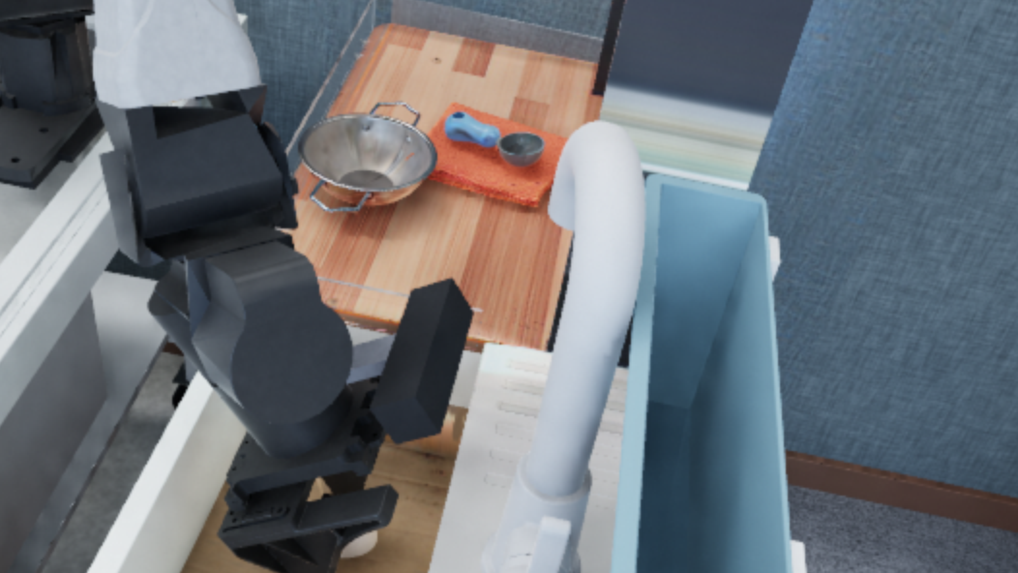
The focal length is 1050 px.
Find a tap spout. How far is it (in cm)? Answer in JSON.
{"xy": [591, 351], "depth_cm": 41.1}
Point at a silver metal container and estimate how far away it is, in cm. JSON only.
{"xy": [359, 175], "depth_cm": 76.7}
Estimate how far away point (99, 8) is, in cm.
47.3
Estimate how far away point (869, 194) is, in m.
1.071
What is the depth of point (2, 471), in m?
0.824
